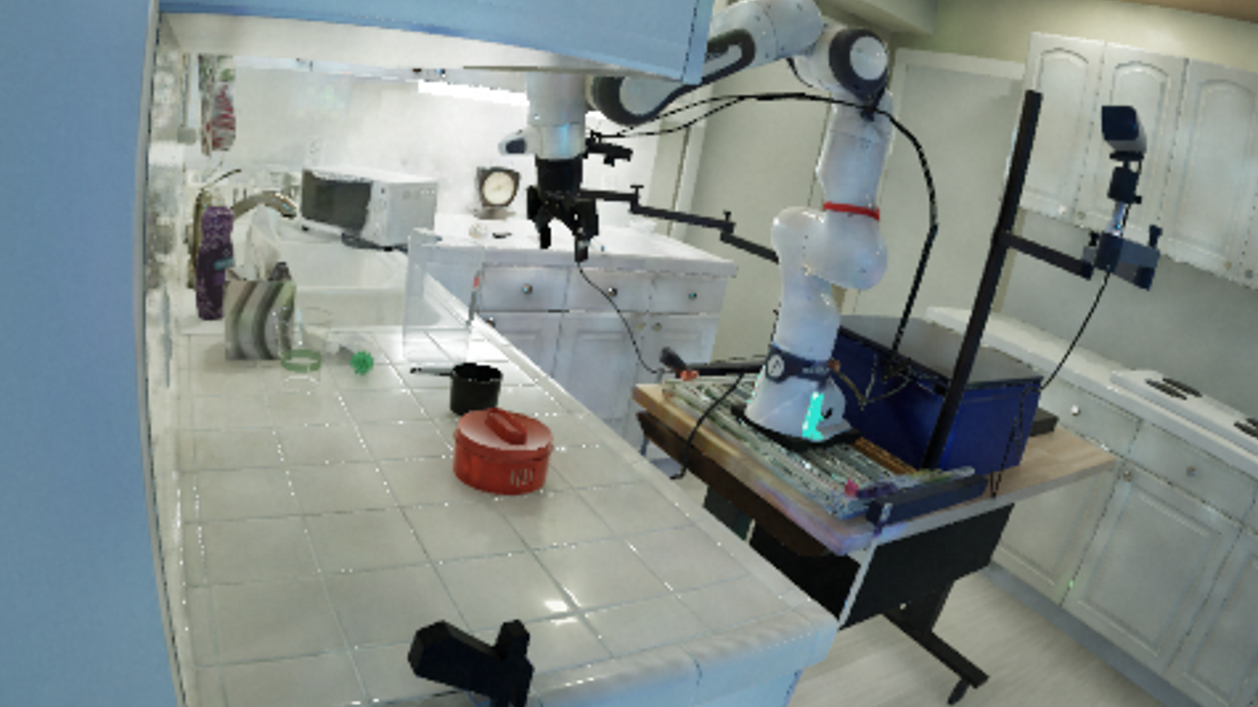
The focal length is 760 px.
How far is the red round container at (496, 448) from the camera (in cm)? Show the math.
True size: about 12.0 cm
Edges: (453, 451), (553, 451)
Apparent size = 553 - 453 = 100 px
Distance from the camera = focal length * true size / apparent size = 760 * 12.0 / 100 = 91.2 cm
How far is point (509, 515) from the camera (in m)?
0.86
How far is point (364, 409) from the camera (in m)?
1.06
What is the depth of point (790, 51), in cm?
107.6
